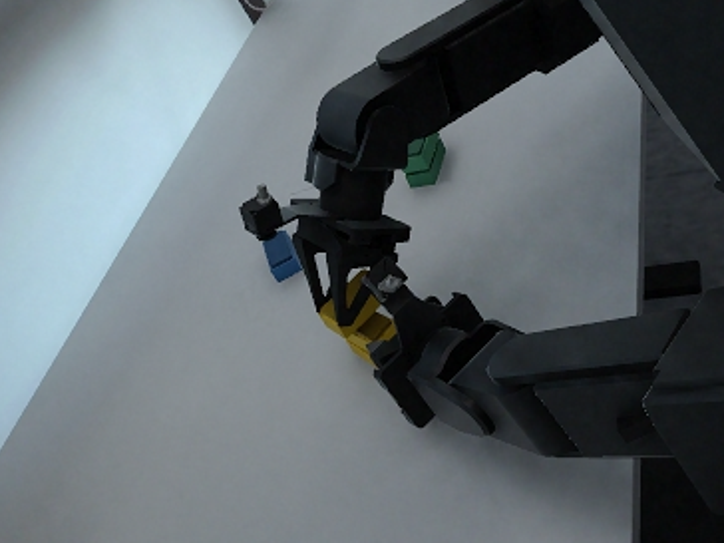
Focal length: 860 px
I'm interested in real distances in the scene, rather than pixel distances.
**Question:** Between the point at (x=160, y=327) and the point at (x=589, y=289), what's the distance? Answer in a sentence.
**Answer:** The actual distance between the point at (x=160, y=327) and the point at (x=589, y=289) is close to 50.9 centimeters.

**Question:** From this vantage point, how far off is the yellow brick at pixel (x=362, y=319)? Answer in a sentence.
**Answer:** The estimated depth of the yellow brick at pixel (x=362, y=319) from the camera is 78.9 centimeters.

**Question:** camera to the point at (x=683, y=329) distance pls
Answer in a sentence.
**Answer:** The point at (x=683, y=329) lies at roughly 46.0 centimeters from the camera.

